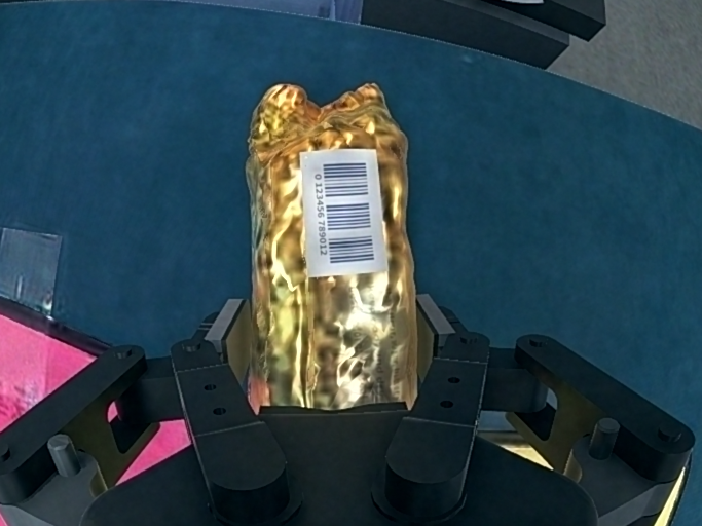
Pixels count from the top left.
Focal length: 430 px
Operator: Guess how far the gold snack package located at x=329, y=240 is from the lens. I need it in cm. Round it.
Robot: approx. 13 centimeters
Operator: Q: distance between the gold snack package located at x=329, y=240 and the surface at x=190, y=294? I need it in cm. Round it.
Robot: approx. 11 centimeters
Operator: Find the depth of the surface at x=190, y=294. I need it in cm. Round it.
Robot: approx. 21 centimeters
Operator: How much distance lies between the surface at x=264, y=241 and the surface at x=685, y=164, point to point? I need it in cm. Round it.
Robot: approx. 28 centimeters
